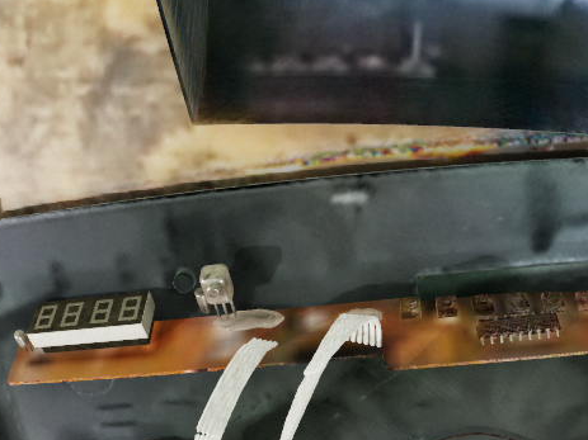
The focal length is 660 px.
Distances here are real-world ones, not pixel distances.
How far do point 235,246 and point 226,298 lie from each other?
0.051 ft

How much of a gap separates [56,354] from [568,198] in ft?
0.515

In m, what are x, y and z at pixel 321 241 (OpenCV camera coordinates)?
(0.008, 0.006, 0.182)

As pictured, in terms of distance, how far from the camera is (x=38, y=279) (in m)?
0.193

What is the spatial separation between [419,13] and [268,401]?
0.122 metres

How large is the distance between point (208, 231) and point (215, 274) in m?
0.015

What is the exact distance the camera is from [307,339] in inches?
6.98

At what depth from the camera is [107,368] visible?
18.1cm

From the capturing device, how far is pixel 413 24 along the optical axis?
0.171 m

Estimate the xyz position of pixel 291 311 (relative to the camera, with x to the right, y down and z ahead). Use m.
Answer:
(-0.001, 0.026, 0.186)

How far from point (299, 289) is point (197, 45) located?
0.073 m

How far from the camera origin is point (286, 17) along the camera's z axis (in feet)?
0.570

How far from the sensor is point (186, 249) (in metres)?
0.186

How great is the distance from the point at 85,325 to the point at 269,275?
0.055 meters

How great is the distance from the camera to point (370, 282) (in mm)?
183

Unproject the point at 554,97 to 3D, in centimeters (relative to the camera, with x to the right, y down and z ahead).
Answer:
(6.9, -3.4, 16.5)

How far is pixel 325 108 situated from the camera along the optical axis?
167 millimetres

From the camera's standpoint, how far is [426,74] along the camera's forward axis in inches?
6.70
